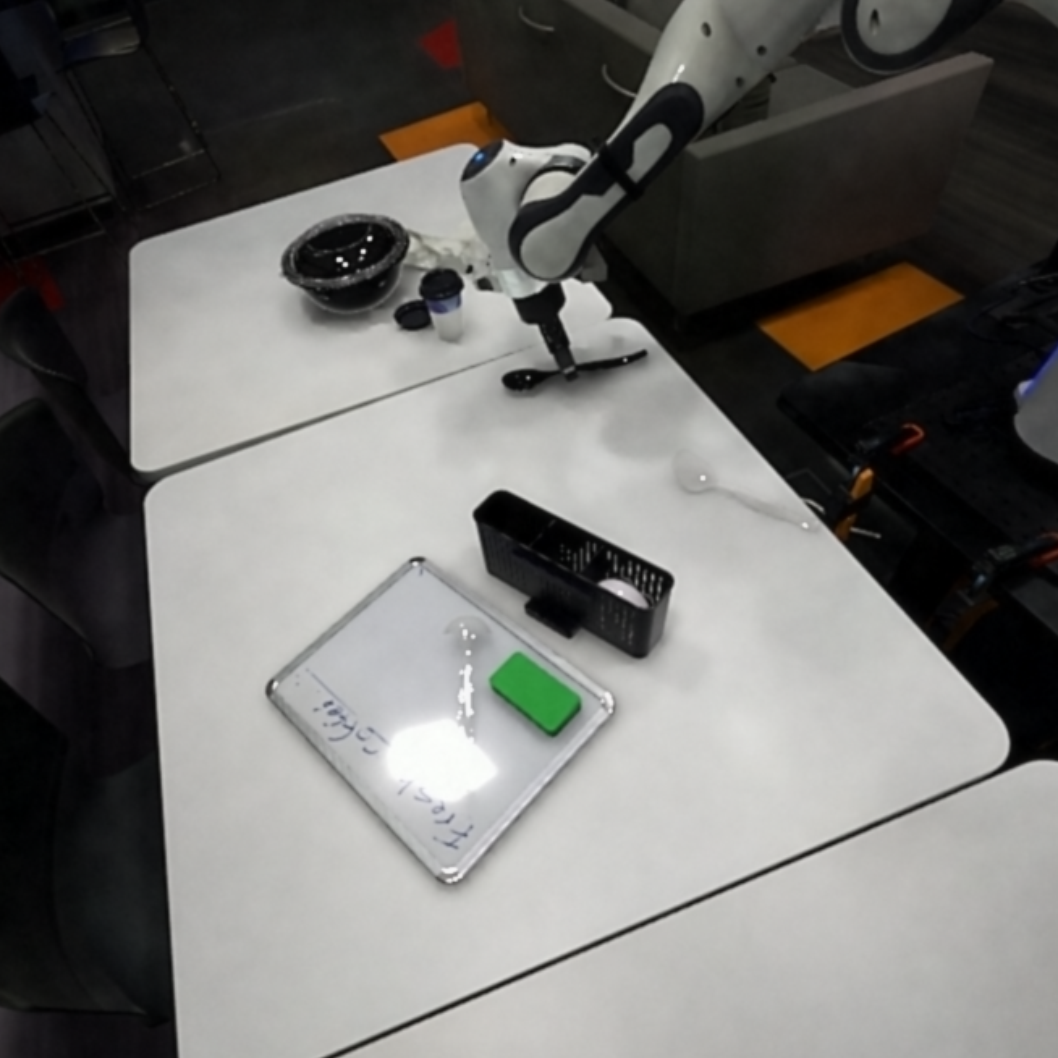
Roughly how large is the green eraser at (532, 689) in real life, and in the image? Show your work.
Physical size ~ 10.5 cm
Edges: (502, 665), (571, 721)
Size in the image = sqrt((571 - 502)**2 + (721 - 665)**2) = 89 px
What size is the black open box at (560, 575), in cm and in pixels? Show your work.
Physical size ~ 26.1 cm
Edges: (477, 534), (664, 628)
Size in the image = sqrt((664 - 477)**2 + (628 - 534)**2) = 209 px
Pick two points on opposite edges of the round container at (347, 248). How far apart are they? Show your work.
Physical size ~ 25.0 cm
Edges: (281, 265), (405, 234)
Size in the image = sqrt((405 - 281)**2 + (265 - 234)**2) = 128 px
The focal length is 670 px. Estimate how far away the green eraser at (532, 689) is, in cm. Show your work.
Distance from the camera = focal length * physical size / size in the image = 670 * 10.5 / 89 = 79.0 cm
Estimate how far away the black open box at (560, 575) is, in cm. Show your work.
Distance from the camera = focal length * physical size / size in the image = 670 * 26.1 / 209 = 83.7 cm
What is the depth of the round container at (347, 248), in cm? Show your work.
Distance from the camera = focal length * physical size / size in the image = 670 * 25.0 / 128 = 130.9 cm
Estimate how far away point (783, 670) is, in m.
0.782
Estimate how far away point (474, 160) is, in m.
0.855
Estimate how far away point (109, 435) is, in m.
1.429
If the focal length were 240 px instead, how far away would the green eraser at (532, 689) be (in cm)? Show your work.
Distance from the camera = focal length * physical size / size in the image = 240 * 10.5 / 89 = 28.3 cm
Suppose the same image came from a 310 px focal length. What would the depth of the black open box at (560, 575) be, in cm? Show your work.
Distance from the camera = focal length * physical size / size in the image = 310 * 26.1 / 209 = 38.7 cm
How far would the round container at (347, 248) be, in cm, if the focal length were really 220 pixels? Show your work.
Distance from the camera = focal length * physical size / size in the image = 220 * 25.0 / 128 = 43.0 cm
